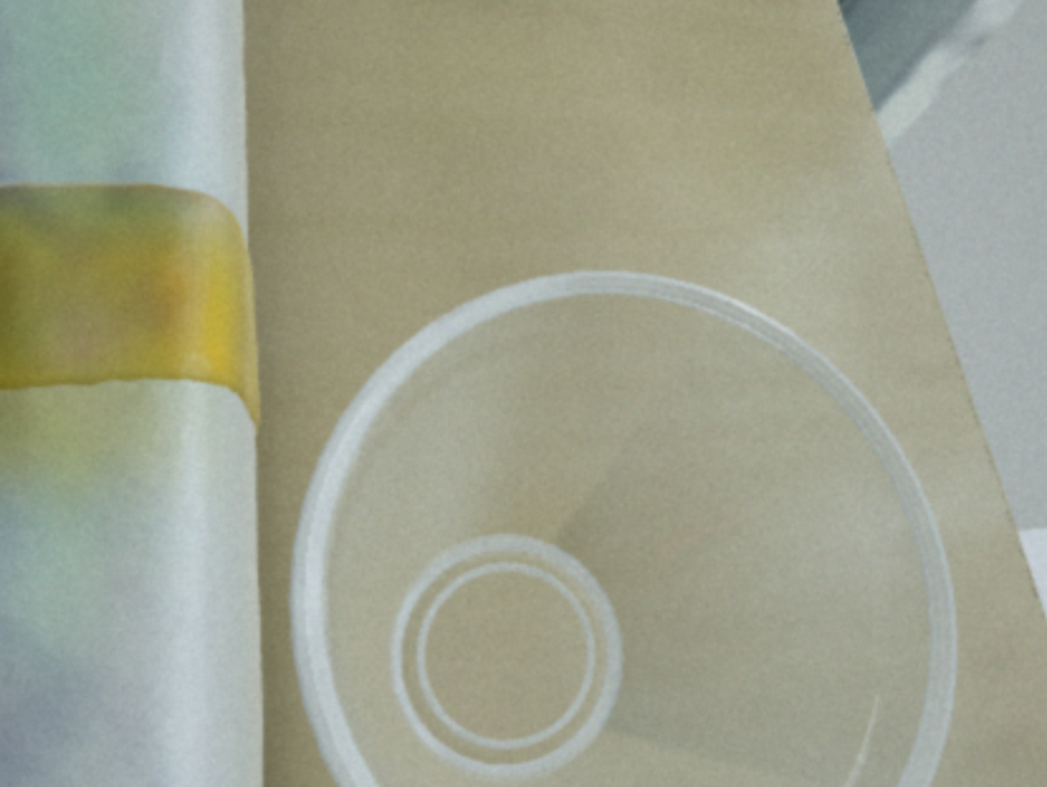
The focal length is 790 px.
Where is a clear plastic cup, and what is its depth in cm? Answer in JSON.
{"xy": [603, 499], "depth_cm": 18.7}
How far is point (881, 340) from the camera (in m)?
0.285
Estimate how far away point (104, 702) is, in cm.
13.0
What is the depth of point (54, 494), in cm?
13.6
